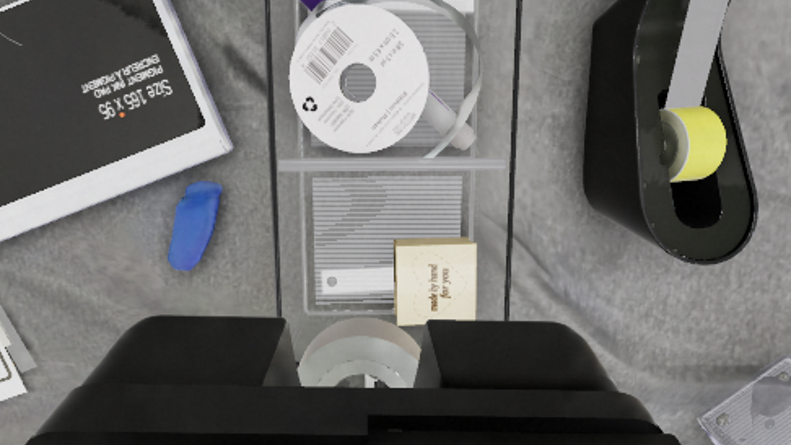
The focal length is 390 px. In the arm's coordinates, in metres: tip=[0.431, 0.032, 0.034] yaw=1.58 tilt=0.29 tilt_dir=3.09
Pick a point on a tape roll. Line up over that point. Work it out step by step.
Tape roll: pixel (692, 158)
Where the gripper would land: (363, 285)
Error right in the image ≈ 0.166 m
Error up in the image ≈ 0.091 m
Image right, in the arm's axes = (cos(yaw), sin(yaw)) = (cos(1.58), sin(1.58)) = (-0.009, 1.000)
Image up, in the arm's axes = (-sin(yaw), cos(yaw)) = (-1.000, -0.009)
Move = error right × image right + error up × image up = 0.166 × (-0.009, 1.000) + 0.091 × (-1.000, -0.009) = (-0.092, 0.165) m
Goal = tip + move = (0.431, 0.032) + (-0.092, 0.165) = (0.339, 0.197) m
Distance to move = √((-0.092)² + 0.165²) = 0.189 m
Lined up before moving (within 0.02 m)? 0.189 ≥ 0.02, so no
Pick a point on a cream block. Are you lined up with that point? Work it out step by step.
Cream block: pixel (427, 282)
Where the gripper would land: (363, 285)
Error right in the image ≈ 0.039 m
Error up in the image ≈ 0.012 m
Image right, in the arm's axes = (cos(yaw), sin(yaw)) = (cos(1.58), sin(1.58)) = (-0.009, 1.000)
Image up, in the arm's axes = (-sin(yaw), cos(yaw)) = (-1.000, -0.009)
Move = error right × image right + error up × image up = 0.039 × (-0.009, 1.000) + 0.012 × (-1.000, -0.009) = (-0.012, 0.039) m
Goal = tip + move = (0.431, 0.032) + (-0.012, 0.039) = (0.419, 0.071) m
Distance to move = √((-0.012)² + 0.039²) = 0.041 m
Lined up (within 0.02 m)? 0.041 ≥ 0.02, so no
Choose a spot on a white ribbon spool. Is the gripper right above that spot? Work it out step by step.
White ribbon spool: pixel (321, 111)
Where the gripper would land: (363, 285)
Error right in the image ≈ -0.026 m
Error up in the image ≈ 0.114 m
Image right, in the arm's axes = (cos(yaw), sin(yaw)) = (cos(1.58), sin(1.58)) = (-0.009, 1.000)
Image up, in the arm's axes = (-sin(yaw), cos(yaw)) = (-1.000, -0.009)
Move = error right × image right + error up × image up = -0.026 × (-0.009, 1.000) + 0.114 × (-1.000, -0.009) = (-0.114, -0.027) m
Goal = tip + move = (0.431, 0.032) + (-0.114, -0.027) = (0.317, 0.005) m
Distance to move = √((-0.114)² + (-0.027)²) = 0.117 m
Lined up (within 0.02 m)? 0.117 ≥ 0.02, so no
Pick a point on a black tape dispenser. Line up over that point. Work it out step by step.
Black tape dispenser: pixel (668, 61)
Where the gripper would land: (363, 285)
Error right in the image ≈ 0.163 m
Error up in the image ≈ 0.144 m
Image right, in the arm's axes = (cos(yaw), sin(yaw)) = (cos(1.58), sin(1.58)) = (-0.009, 1.000)
Image up, in the arm's axes = (-sin(yaw), cos(yaw)) = (-1.000, -0.009)
Move = error right × image right + error up × image up = 0.163 × (-0.009, 1.000) + 0.144 × (-1.000, -0.009) = (-0.145, 0.162) m
Goal = tip + move = (0.431, 0.032) + (-0.145, 0.162) = (0.286, 0.194) m
Distance to move = √((-0.145)² + 0.162²) = 0.217 m
Lined up before moving (within 0.02 m)? 0.217 ≥ 0.02, so no
